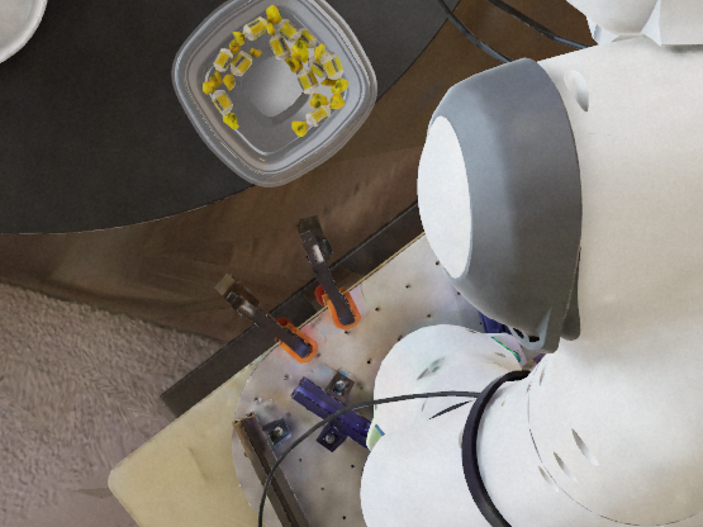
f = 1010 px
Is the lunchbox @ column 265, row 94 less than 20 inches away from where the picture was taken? no
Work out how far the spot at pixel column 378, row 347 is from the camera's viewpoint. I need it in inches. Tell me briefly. Its depth is about 41.8 inches.
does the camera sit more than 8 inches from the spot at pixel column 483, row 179 yes
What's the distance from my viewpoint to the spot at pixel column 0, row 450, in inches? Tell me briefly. 68.2 inches from the camera.
